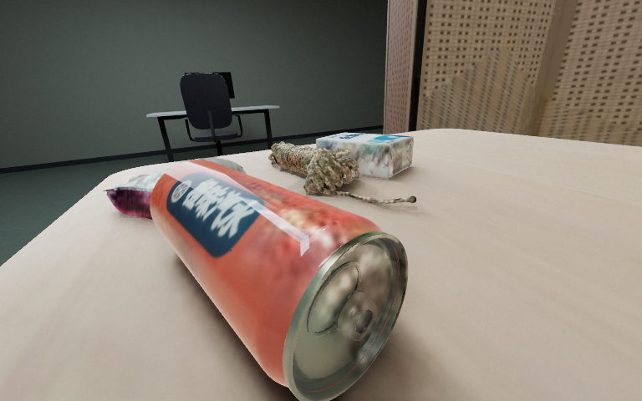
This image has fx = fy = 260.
- 3D dist the spot at (347, 238) to the orange red can @ (327, 265) (millimeters): 11
- the spot at (634, 269) ↔ the spot at (425, 338) distance (millimeters): 125
- the orange red can @ (327, 265) observed depth (millimeters): 64
- farther target (the spot at (425, 338), the spot at (634, 269)): spot at (634, 269)
- distance camera to the spot at (337, 225) (millimeters): 74
- the spot at (483, 321) distance to camera (millimeters): 109
- farthest of the spot at (347, 238) and the spot at (427, 208): spot at (427, 208)
